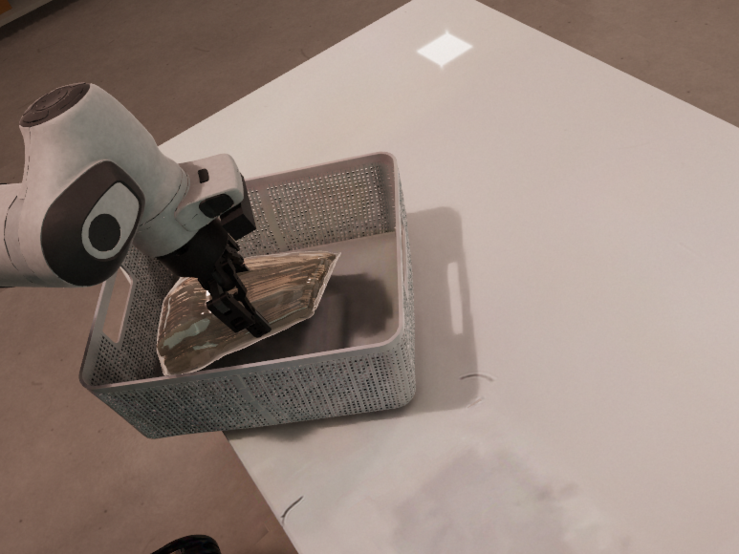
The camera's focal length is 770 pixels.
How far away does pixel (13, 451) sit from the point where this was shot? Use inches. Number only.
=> 75.8
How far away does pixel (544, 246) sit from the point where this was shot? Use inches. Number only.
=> 37.7
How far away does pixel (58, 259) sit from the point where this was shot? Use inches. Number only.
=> 25.2
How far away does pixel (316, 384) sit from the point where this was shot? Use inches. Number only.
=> 31.7
